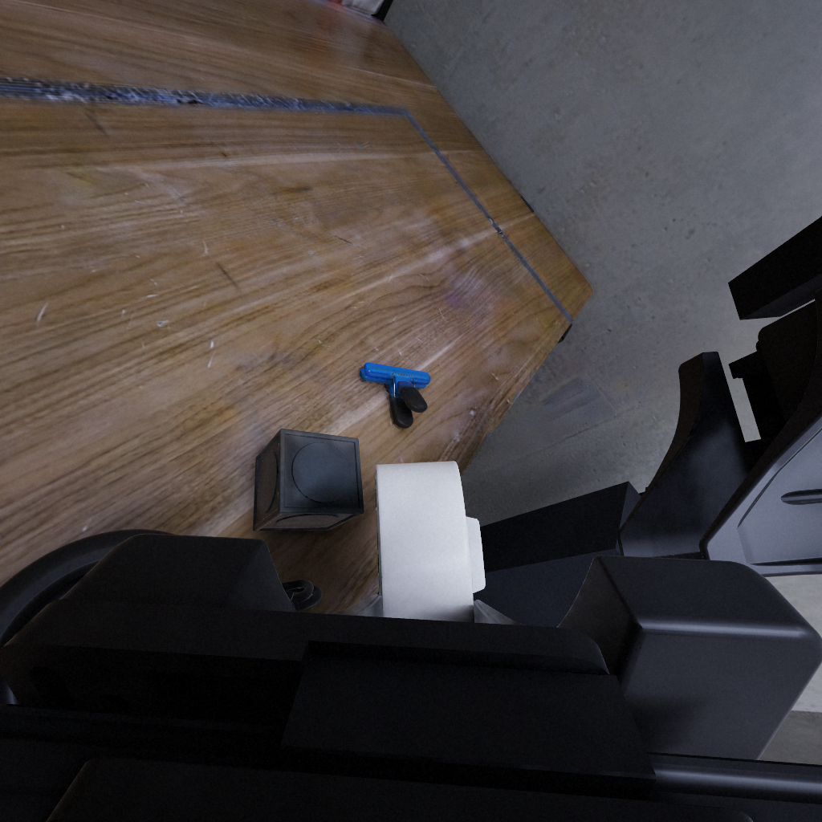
- the dark grey block at pixel (309, 482) ahead of fingertips along the gripper's axis: 9.4 cm
- left or right from the fingertips to the dark grey block at pixel (309, 482): left
